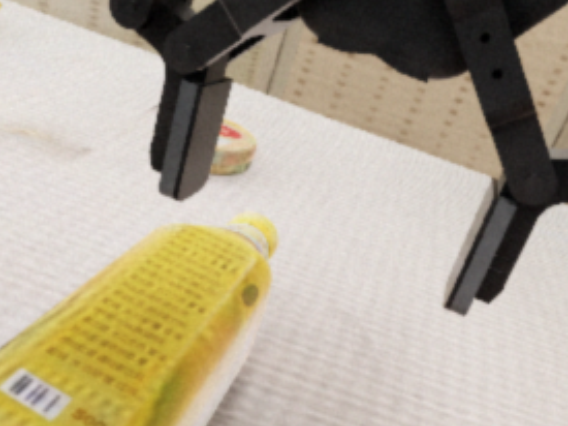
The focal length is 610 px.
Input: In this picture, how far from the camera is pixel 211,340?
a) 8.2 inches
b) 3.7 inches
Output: a
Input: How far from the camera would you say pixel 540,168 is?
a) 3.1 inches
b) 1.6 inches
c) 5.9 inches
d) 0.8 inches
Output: c
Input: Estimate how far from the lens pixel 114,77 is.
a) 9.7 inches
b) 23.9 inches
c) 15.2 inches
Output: b
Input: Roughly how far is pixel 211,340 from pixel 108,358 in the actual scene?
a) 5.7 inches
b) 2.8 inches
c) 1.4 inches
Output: c
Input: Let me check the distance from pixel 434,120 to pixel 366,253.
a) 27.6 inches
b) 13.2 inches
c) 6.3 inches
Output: a
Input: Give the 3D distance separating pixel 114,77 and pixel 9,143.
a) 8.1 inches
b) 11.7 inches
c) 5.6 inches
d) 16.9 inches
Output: a
